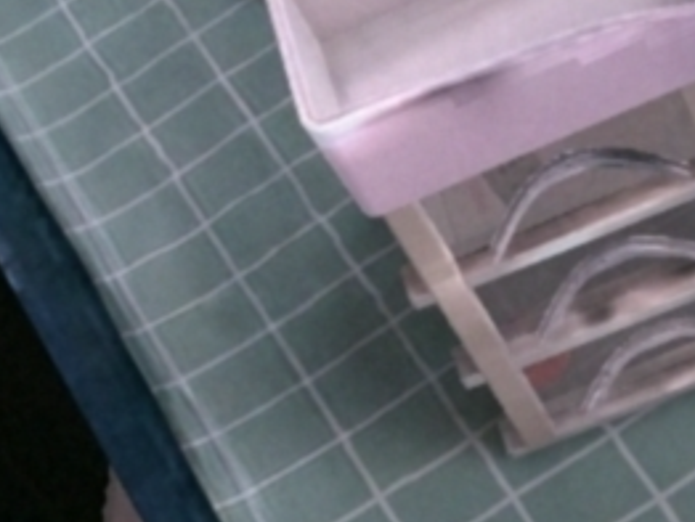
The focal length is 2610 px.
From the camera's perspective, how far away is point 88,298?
1272mm

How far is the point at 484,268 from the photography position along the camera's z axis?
1.024 meters

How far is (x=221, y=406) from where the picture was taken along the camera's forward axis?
119.7 centimetres

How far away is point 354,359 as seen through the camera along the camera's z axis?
1.188 metres

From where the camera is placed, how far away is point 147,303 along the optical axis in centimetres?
124.7

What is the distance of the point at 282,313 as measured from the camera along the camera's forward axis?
1219 millimetres

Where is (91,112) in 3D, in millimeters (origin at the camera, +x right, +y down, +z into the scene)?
(-132, -76, 1339)

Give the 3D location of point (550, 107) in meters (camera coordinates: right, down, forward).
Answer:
(0.074, -0.056, 0.959)

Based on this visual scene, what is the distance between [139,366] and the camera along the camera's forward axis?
1.220 m

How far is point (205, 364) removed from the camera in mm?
1216

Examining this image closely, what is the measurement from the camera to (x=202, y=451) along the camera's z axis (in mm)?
1182
